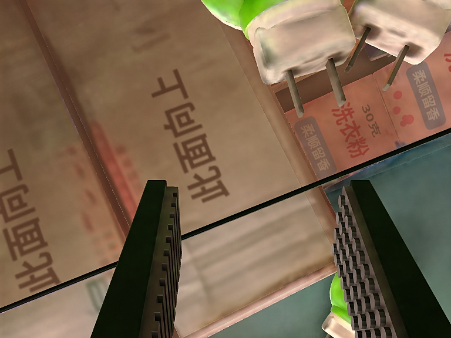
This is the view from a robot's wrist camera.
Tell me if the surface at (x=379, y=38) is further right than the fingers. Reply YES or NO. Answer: YES.
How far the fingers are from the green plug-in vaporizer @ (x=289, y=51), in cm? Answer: 4.9
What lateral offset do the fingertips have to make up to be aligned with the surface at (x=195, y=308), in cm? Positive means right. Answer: -2.3
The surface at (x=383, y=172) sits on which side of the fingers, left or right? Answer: right
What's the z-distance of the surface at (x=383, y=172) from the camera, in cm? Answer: 44.2
